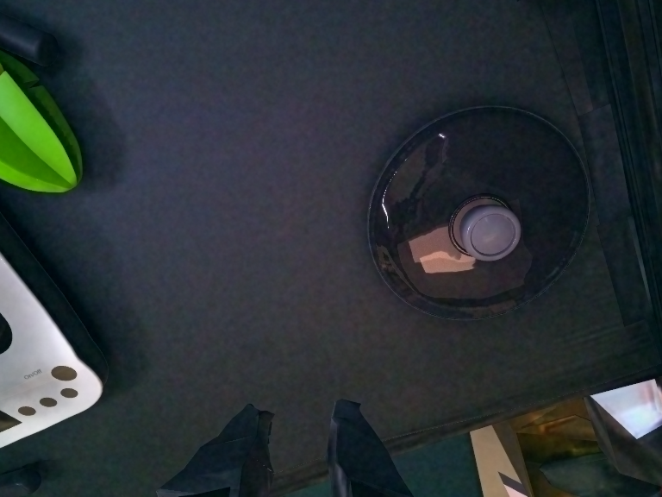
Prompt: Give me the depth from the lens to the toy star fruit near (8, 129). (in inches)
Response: Roughly 7.0 inches from the viewpoint.

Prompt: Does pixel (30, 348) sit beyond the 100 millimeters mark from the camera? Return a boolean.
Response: true

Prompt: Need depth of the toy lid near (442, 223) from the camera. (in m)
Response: The camera is 0.206 meters from the toy lid near (442, 223).

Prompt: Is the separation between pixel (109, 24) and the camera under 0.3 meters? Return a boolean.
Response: true

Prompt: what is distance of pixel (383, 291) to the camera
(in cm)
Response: 23.8 centimeters or so.

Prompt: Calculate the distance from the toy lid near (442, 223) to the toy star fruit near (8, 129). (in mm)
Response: roughly 203 millimeters

